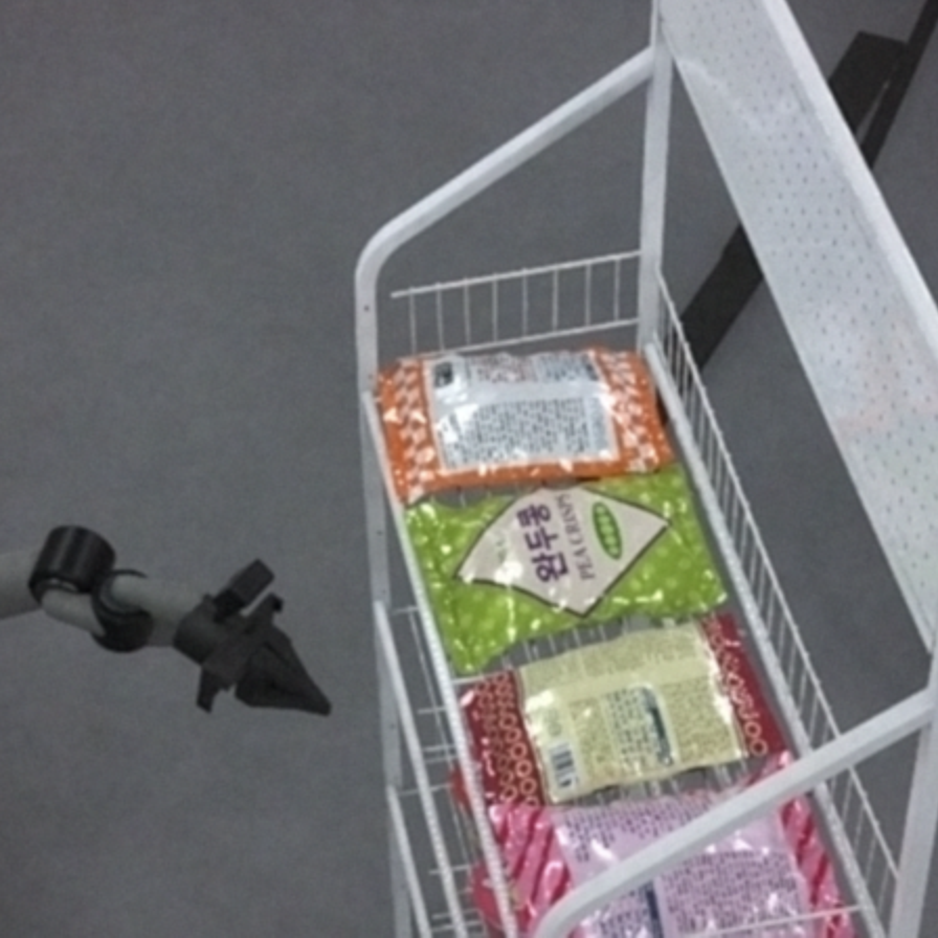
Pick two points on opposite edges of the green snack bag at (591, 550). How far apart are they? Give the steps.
Real span ~ 22.0 cm
Edge pixels: (429, 593), (698, 522)
Span in pixels = sqrt((698 - 429)**2 + (593 - 522)**2) = 278 px
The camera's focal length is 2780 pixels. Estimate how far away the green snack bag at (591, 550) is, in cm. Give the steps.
Distance from the camera = focal length * real span / span in pixels = 2780 * 22.0 / 278 = 220.0 cm
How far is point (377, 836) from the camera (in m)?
3.096
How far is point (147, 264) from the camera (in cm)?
382.1
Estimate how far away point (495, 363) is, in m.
2.315
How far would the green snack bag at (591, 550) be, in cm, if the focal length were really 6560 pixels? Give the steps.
Distance from the camera = focal length * real span / span in pixels = 6560 * 22.0 / 278 = 519.1 cm
